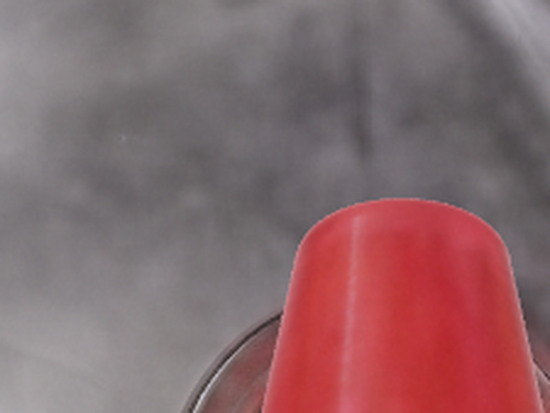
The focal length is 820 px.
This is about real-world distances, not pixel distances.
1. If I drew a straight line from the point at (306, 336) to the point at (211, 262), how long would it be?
7.8 centimeters
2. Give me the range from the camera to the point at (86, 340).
25.2 centimeters
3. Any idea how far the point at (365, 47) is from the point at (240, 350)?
12.0 centimeters
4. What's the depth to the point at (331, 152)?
27.5 centimeters
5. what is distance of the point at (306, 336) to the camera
18.8 centimeters
